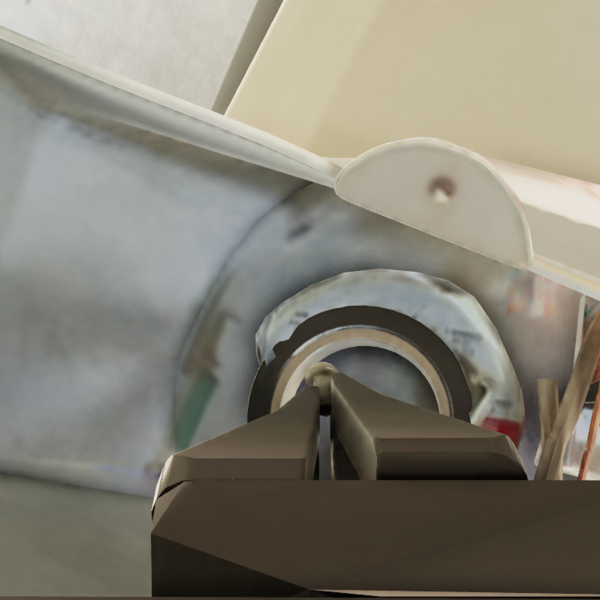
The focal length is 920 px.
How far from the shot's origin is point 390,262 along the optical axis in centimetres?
23.8

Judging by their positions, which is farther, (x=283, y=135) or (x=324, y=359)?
(x=283, y=135)

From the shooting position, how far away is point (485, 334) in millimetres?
212

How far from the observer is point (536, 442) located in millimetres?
228

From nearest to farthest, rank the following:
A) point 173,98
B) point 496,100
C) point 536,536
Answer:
point 536,536 → point 173,98 → point 496,100

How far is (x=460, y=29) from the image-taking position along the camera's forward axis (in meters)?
0.30

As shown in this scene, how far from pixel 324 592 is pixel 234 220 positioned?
141 mm

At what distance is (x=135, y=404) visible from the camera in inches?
9.05

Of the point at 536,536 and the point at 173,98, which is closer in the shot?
the point at 536,536

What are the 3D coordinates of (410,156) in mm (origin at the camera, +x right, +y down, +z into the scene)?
(16, -21, 135)

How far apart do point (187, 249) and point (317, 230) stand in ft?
0.11

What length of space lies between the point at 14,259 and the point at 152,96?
70mm

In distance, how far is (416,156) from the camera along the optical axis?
13.5 centimetres

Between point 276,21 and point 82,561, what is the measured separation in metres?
0.20

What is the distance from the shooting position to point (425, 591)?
106mm

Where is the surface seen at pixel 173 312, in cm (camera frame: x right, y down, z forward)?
(-3.2, 0.3, 23.3)

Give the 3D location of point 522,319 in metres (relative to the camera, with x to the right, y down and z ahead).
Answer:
(0.057, 0.005, 0.235)

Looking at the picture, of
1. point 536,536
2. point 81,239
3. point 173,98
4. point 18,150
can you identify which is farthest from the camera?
point 81,239

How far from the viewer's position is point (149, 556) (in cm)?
21.1

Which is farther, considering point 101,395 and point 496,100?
point 496,100

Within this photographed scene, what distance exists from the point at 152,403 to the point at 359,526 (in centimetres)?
12.6

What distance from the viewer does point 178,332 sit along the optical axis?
23.6cm
